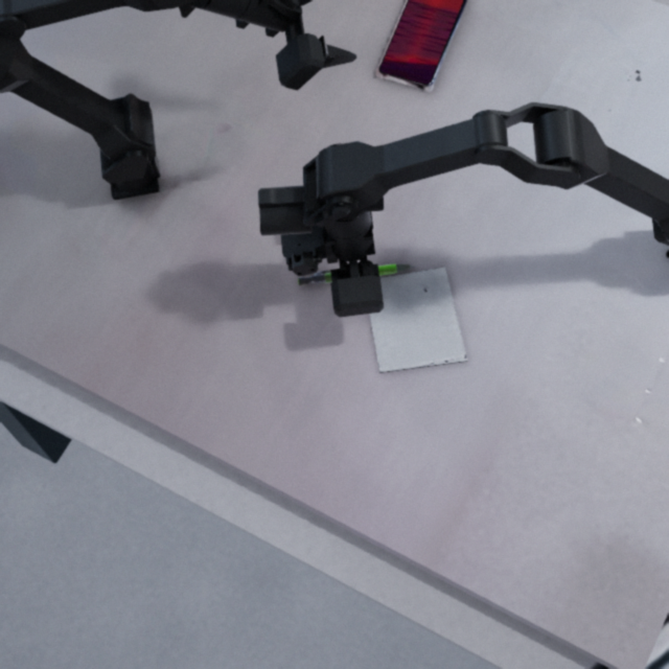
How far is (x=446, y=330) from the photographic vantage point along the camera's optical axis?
192.4cm

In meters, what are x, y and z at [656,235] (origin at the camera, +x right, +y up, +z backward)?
(0.391, 0.120, -1.820)

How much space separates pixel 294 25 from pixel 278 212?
0.22 m

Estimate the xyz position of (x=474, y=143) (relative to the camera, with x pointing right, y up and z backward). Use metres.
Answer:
(0.151, 0.207, -1.630)

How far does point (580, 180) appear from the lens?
1.67 meters

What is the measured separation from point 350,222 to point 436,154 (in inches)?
6.35

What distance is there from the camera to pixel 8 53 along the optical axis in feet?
5.58

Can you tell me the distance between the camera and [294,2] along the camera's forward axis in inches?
66.74

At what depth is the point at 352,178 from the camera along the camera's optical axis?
1.69m

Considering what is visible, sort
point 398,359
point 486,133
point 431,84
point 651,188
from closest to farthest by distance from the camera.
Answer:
point 486,133, point 651,188, point 398,359, point 431,84

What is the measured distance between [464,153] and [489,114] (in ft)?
0.16

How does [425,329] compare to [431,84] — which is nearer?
[425,329]

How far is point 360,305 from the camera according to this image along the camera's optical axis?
1835 mm

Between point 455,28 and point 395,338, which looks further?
point 455,28

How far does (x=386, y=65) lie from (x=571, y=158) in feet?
1.69

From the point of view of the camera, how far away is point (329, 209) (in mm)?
1712

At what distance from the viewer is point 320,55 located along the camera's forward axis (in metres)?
1.70

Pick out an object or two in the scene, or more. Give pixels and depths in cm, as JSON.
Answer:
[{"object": "smartphone", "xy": [416, 45], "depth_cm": 208.3}]
